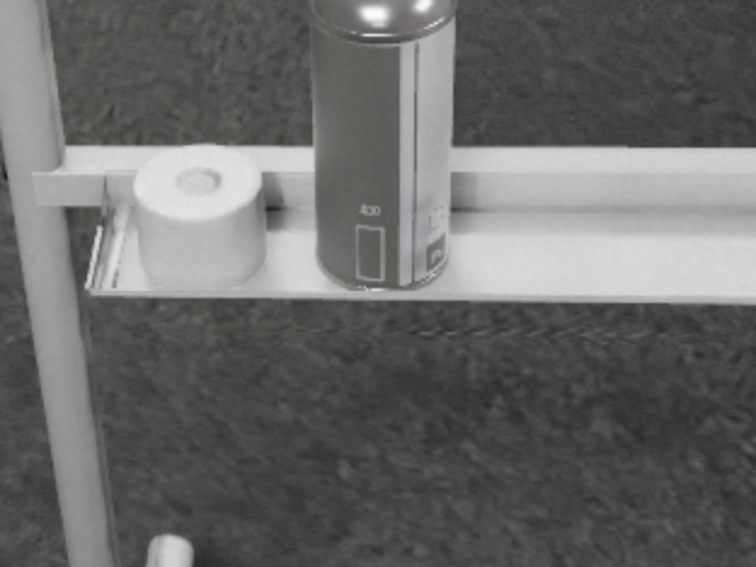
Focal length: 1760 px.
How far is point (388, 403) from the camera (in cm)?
174.0
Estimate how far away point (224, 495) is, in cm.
165.2
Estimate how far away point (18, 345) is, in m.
1.839
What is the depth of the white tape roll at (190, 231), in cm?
89.8
